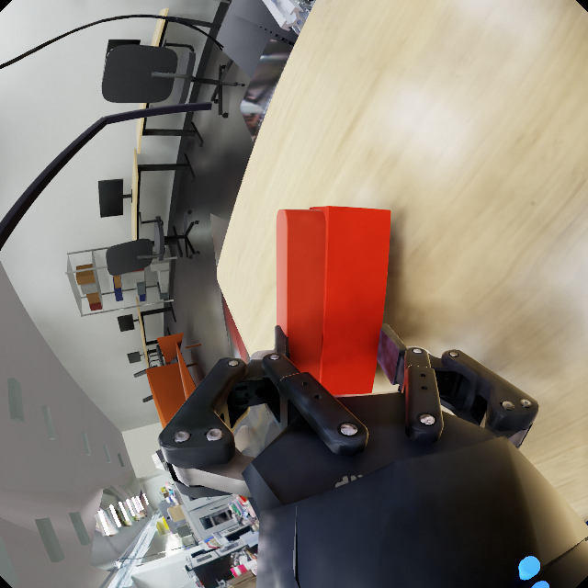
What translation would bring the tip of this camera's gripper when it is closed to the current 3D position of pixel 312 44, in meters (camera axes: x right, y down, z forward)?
(-0.007, -0.259, 0.012)

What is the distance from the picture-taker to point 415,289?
164 mm

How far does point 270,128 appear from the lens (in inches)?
10.39

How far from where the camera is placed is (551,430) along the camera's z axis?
0.093m

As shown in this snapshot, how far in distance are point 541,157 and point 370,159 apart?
113 millimetres

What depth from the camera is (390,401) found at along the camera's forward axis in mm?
95

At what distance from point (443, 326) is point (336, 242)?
82 mm

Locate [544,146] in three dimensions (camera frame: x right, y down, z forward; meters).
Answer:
(0.119, -0.070, 0.082)

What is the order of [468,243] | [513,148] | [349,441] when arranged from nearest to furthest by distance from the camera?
1. [349,441]
2. [513,148]
3. [468,243]

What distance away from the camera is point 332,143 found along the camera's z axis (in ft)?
0.653

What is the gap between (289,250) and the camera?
13.8 centimetres

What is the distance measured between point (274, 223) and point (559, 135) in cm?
25.7

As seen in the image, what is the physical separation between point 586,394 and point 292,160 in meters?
0.282

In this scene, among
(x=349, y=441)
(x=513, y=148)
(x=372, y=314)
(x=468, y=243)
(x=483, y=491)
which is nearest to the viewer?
(x=483, y=491)

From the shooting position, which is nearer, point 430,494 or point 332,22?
point 430,494

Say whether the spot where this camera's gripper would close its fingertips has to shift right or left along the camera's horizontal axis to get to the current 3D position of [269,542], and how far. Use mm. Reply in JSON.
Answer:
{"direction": "left", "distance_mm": 29}

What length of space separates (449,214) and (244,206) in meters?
0.257

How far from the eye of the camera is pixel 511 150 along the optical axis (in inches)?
3.83

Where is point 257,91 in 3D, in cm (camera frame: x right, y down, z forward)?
(-6.1, -34.1, 38.5)

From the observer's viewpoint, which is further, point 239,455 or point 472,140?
point 472,140

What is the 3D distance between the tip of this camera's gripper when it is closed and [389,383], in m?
0.062

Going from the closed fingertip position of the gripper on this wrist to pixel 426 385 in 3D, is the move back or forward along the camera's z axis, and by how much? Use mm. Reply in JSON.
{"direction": "back", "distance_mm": 83}

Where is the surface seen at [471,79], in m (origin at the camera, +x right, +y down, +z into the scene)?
(0.098, -0.118, 0.100)

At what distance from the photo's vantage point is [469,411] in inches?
4.07

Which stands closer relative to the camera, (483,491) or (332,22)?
(483,491)

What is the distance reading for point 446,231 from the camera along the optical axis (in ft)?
0.460

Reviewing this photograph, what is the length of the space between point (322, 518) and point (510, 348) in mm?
135
